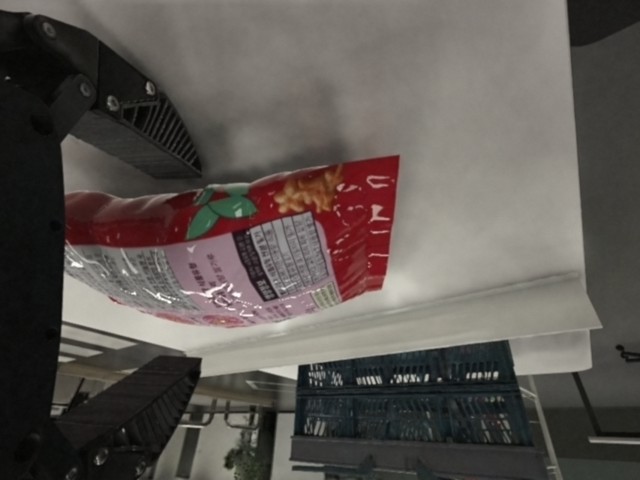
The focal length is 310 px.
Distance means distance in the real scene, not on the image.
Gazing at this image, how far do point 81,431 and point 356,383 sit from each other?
0.38 metres

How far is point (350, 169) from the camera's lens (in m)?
0.12

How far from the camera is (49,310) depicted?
6.8cm

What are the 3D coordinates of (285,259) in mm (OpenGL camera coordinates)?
(-18, -10, -151)

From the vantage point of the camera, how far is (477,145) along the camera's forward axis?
15.9 centimetres

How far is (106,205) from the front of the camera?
0.16 m

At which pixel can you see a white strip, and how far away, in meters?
[461, 325], 0.307 meters

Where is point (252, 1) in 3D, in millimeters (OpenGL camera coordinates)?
(-25, 85, -109)

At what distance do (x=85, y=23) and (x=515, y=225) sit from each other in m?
0.26

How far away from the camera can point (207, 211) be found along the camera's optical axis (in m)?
0.14

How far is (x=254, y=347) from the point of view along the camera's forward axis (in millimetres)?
475

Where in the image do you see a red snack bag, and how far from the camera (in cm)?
(319, 240), 14.6 cm

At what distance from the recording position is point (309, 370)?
0.47m

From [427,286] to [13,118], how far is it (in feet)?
0.98

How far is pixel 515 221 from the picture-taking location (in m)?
0.21

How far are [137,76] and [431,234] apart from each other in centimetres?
19.7

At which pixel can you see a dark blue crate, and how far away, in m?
[437,460], 0.337 m

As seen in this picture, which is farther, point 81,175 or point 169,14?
point 81,175

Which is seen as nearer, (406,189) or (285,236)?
(285,236)

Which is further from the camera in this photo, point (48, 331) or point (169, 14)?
point (169, 14)
